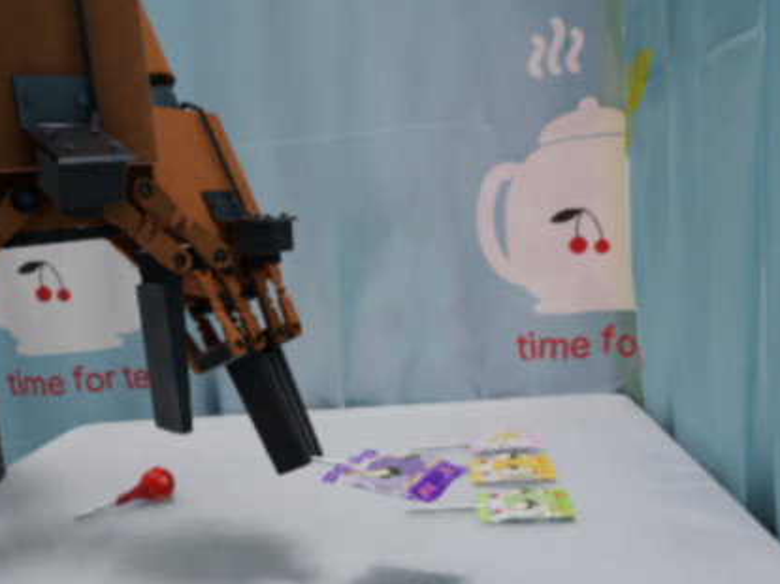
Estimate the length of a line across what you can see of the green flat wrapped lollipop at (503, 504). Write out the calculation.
Physical size: about 10.9 cm
Edge pixels: (405, 508), (570, 502)
Size in pixels = sqrt((570 - 405)^2 + (508 - 502)^2) = 165 px
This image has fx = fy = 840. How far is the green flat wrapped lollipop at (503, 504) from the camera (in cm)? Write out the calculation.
Depth = focal length * physical size / size in pixels = 840 * 10.9 / 165 = 55.5 cm
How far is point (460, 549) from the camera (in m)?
0.499
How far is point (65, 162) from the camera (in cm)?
27.0
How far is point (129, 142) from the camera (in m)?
0.316
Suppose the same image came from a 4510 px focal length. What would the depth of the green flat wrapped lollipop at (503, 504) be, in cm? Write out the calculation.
Depth = focal length * physical size / size in pixels = 4510 * 10.9 / 165 = 297.9 cm
